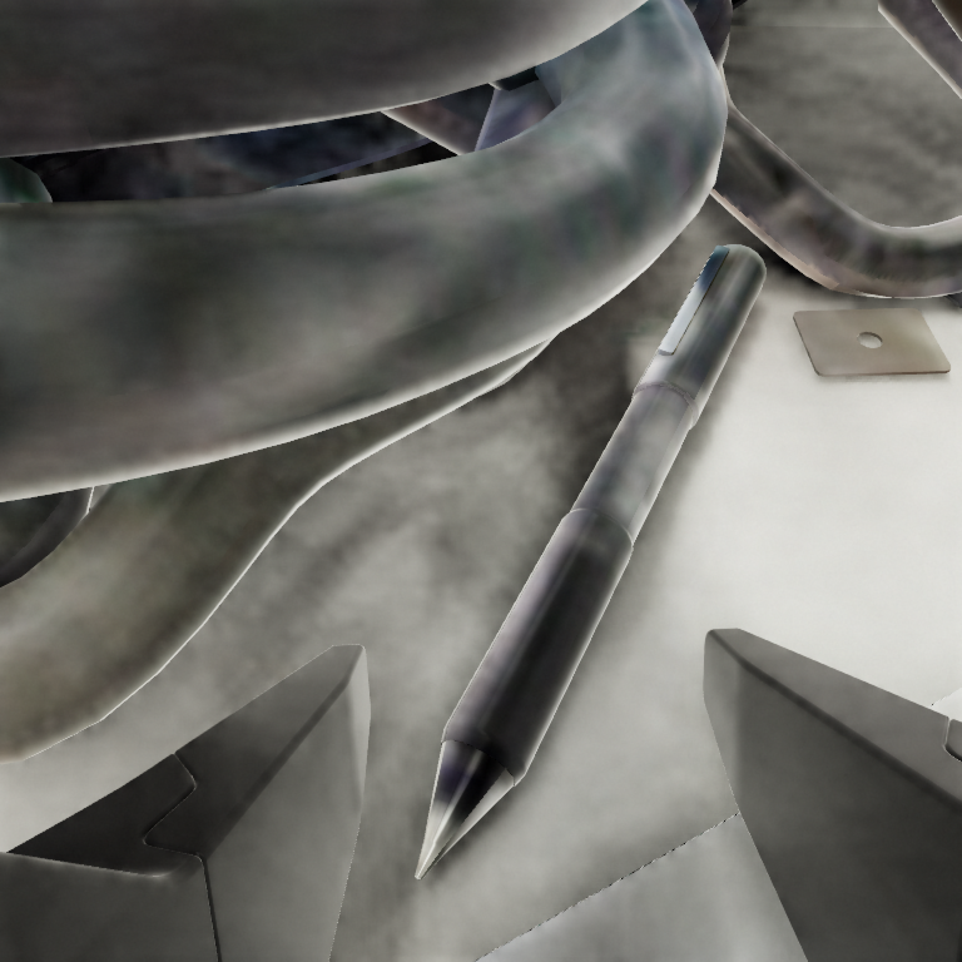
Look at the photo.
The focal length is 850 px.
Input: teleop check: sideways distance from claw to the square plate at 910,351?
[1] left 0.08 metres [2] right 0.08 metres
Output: 2
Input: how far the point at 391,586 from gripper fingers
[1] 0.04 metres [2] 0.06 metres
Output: 1
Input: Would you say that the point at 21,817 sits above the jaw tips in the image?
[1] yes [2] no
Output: 2
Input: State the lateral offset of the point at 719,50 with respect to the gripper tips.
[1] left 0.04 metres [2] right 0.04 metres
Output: 2
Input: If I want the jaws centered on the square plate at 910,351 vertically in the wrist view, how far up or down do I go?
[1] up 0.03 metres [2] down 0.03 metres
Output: 1
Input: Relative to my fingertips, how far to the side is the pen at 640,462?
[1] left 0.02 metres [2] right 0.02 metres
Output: 2
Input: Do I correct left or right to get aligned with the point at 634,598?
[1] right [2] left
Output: 1
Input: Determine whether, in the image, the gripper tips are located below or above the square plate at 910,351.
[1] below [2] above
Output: 1
